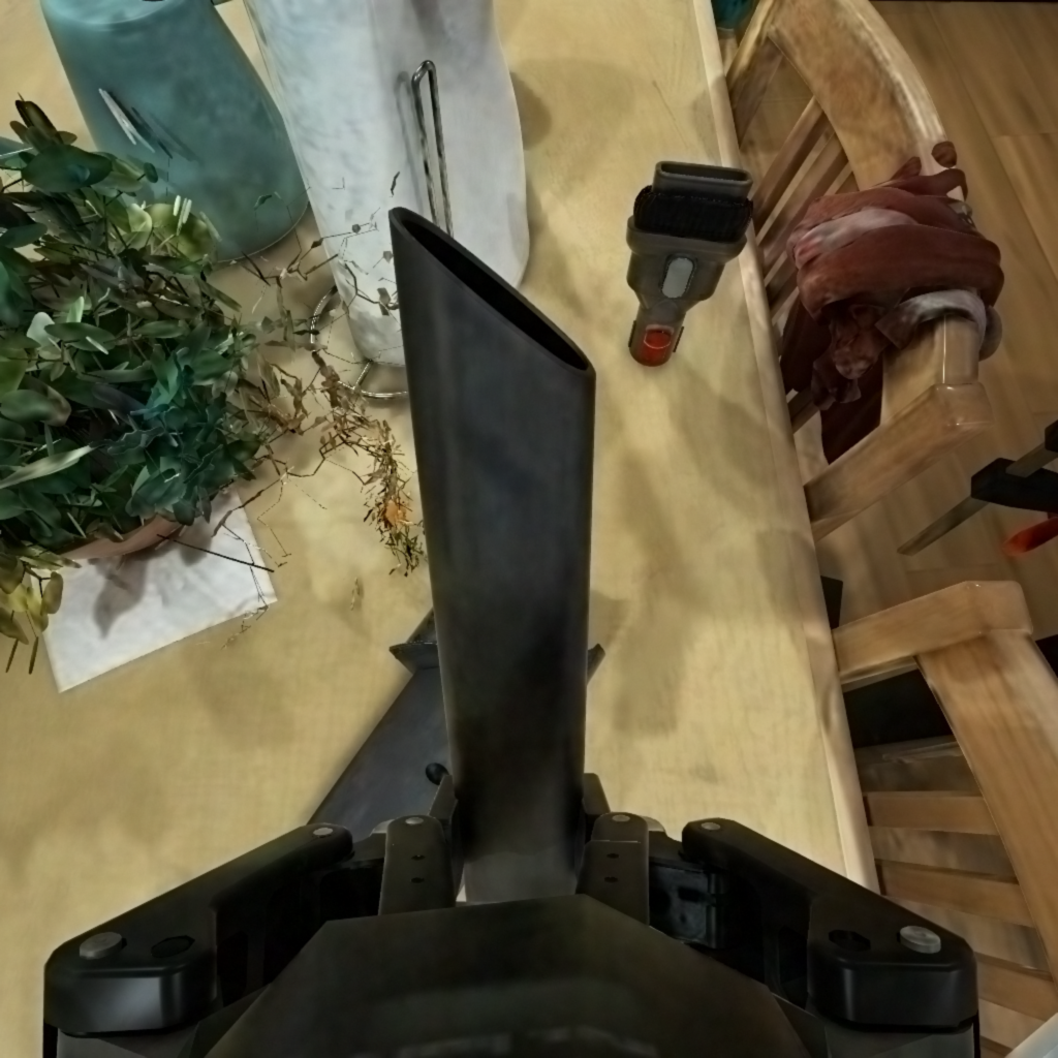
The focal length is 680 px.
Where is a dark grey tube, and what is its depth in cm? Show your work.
Location: (528, 539)
Endpoints: (427, 557), (590, 538)
Size in pixels = sqrt((590 - 427)**2 + (557 - 538)**2) = 164 px
True size ~ 3.3 cm
Distance = focal length * true size / size in pixels = 680 * 3.3 / 164 = 13.7 cm
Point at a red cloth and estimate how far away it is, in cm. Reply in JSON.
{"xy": [932, 236], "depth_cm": 43.1}
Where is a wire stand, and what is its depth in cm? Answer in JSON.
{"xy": [418, 75], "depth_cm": 31.3}
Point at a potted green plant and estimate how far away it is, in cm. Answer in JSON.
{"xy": [111, 417], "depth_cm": 28.9}
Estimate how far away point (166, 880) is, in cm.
39.9
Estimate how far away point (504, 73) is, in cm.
44.2
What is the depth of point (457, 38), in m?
0.367
